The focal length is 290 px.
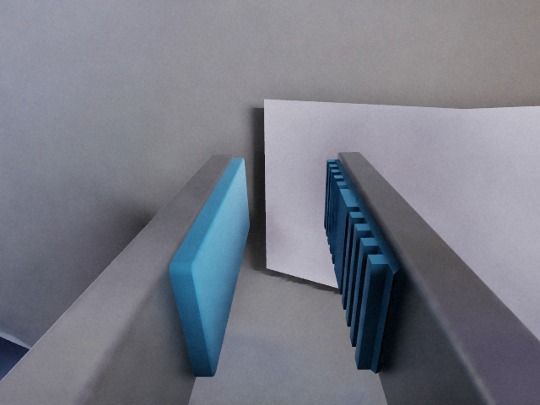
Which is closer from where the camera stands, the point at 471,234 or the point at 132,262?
the point at 132,262

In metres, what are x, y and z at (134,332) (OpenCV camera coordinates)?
(-0.013, 0.012, 0.027)

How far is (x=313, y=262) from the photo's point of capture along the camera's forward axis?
0.100m

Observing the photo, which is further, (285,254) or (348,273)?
(285,254)

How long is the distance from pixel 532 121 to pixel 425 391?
0.108 meters

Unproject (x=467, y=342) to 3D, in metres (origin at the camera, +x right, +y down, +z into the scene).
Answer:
(0.016, 0.012, 0.023)

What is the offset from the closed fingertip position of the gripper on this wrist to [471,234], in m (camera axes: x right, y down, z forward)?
(0.065, 0.014, 0.015)

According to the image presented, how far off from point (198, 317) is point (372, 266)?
24mm

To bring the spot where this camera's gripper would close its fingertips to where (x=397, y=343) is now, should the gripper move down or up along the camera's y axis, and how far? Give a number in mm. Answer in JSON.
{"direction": "down", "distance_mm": 20}

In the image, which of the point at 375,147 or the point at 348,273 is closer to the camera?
the point at 348,273

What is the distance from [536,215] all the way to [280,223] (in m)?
0.088

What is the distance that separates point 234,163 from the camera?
0.072 meters

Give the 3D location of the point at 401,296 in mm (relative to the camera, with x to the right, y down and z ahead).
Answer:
(16, 11, 34)

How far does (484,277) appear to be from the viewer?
0.317 ft

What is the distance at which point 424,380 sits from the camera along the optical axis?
0.028 metres

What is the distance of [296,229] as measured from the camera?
10.0cm

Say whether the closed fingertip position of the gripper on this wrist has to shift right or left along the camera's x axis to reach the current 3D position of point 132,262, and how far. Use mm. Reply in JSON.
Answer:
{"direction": "left", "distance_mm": 21}

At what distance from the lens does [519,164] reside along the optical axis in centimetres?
9.4

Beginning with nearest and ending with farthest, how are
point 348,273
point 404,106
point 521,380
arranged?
point 521,380 < point 348,273 < point 404,106

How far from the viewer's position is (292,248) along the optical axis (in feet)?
0.329

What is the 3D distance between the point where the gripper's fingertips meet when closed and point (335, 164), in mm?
17

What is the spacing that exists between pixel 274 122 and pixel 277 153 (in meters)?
0.011

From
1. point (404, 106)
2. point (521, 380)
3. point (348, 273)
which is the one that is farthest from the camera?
point (404, 106)

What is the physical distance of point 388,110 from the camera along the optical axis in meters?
0.095

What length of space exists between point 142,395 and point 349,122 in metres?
0.091

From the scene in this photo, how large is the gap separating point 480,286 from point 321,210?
0.232 ft

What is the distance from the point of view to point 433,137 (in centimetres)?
9.5
